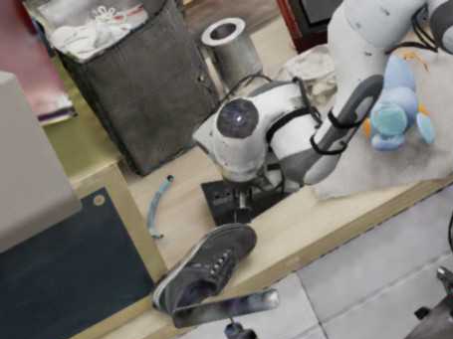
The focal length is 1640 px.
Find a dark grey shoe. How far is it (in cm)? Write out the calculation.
Pixel: (219, 254)
Endpoints: (161, 313), (250, 226)
Size in the image = sqrt((250 - 161)^2 + (313 - 226)^2) = 124 px
Actual size: about 23.8 cm
Depth = focal length * actual size / size in the image = 1640 * 23.8 / 124 = 314.8 cm
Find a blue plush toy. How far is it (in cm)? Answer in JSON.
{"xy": [386, 127], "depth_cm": 320.6}
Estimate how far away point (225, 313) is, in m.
2.60
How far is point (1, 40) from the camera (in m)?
3.05
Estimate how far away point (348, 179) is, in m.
3.27
